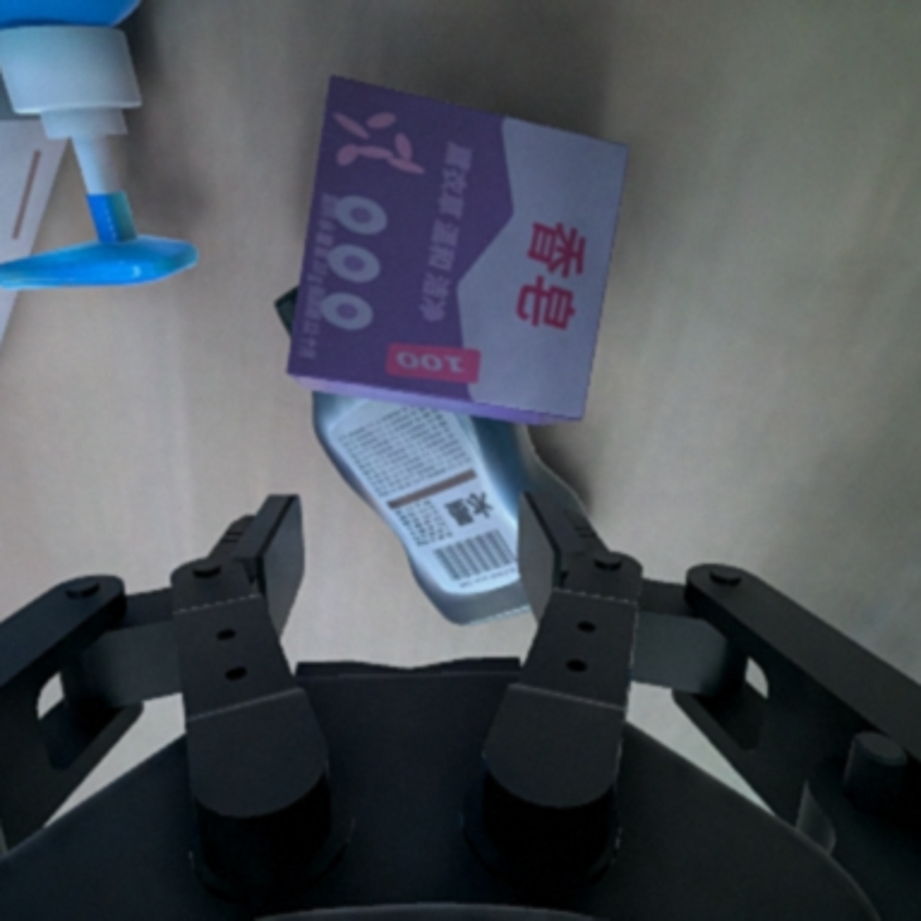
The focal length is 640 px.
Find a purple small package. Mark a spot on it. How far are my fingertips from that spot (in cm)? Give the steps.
Where the fingertips would meet: at (410, 535), depth: about 15.4 cm
Purple small package: at (423, 209), depth: about 14.3 cm
Forward = object depth - fingertip depth = 14.3 - 15.4 = -1.1 cm
Right of the fingertips: about 0.3 cm
Down from the fingertips: about -7.5 cm
Total distance = sqrt(forward^2 + right^2 + down^2) = sqrt((-1.1)^2 + 0.3^2 + (-7.5)^2) = 7.6 cm
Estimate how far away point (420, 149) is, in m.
0.14
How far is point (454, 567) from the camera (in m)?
0.22
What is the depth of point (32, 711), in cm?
8.5
